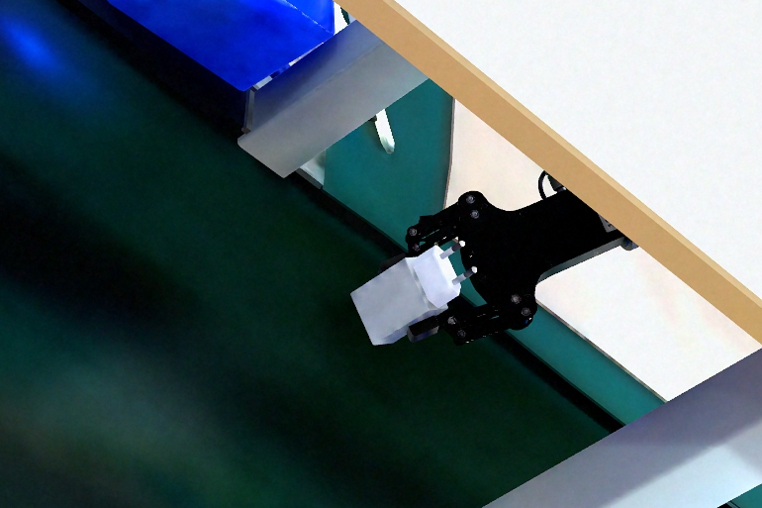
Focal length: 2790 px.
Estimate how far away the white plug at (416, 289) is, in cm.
183.3
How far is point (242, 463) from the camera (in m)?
1.630
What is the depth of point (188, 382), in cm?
162.9
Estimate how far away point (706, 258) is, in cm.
114.0
